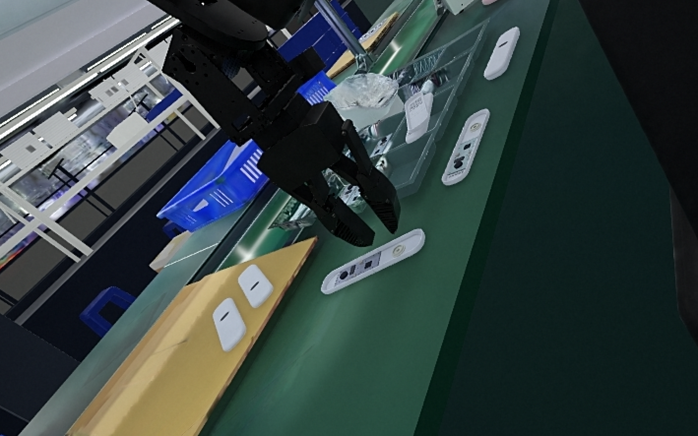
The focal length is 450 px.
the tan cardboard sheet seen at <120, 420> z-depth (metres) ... 0.66
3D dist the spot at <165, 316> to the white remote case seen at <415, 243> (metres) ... 0.61
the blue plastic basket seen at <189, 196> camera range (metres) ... 1.22
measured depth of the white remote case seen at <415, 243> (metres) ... 0.49
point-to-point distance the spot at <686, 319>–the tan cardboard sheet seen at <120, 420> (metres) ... 0.91
